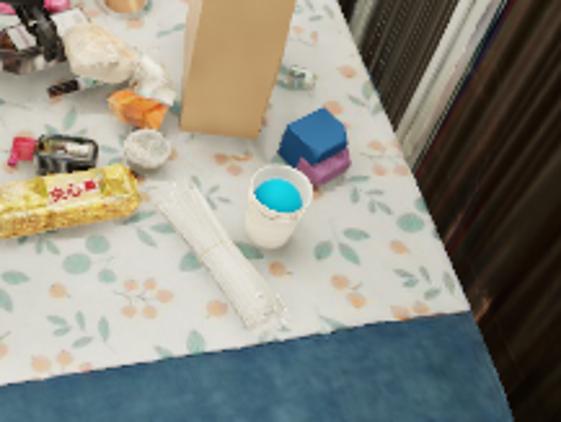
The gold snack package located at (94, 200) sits 3.8 ft from the camera.
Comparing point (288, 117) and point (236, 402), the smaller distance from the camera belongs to point (236, 402).
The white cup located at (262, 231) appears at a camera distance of 3.9 ft.
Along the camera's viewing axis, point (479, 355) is 4.0 ft out.
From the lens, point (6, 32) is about 4.3 ft away.
